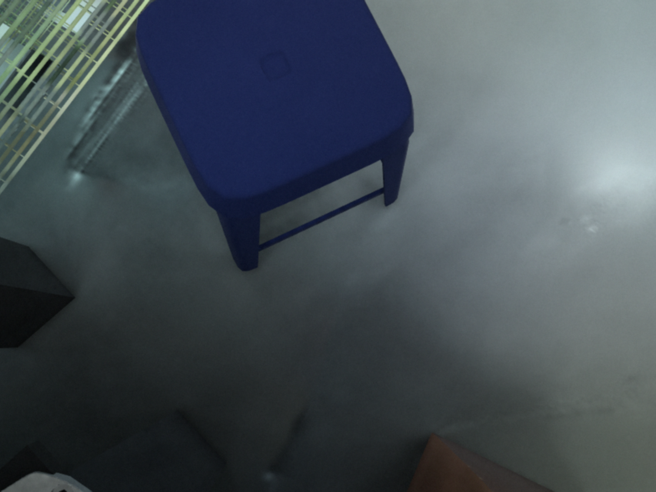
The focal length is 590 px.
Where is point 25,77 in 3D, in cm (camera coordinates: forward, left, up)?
(103.3, 52.0, 29.1)

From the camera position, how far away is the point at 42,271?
1.13 meters

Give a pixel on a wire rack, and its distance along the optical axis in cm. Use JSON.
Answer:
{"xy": [15, 72], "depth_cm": 105.4}

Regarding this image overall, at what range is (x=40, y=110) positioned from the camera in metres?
1.08

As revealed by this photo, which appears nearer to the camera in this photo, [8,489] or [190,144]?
[8,489]

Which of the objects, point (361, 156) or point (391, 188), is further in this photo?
point (391, 188)

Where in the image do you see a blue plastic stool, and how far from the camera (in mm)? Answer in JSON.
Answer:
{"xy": [286, 117], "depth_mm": 805}

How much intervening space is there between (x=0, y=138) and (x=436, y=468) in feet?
3.18

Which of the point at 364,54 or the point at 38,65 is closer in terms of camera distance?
the point at 364,54

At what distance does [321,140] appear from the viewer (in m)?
0.80

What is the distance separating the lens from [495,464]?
111.9cm

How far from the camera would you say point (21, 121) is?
1.05 m

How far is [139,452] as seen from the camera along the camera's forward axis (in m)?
0.82

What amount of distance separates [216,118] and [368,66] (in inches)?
8.79

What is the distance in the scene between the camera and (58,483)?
429 millimetres

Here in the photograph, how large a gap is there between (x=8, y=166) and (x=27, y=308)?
0.26 metres

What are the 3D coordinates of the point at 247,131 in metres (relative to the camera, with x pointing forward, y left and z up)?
(0.800, 0.109, 0.155)

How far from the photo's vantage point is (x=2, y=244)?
1057mm

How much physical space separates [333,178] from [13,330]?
2.168ft
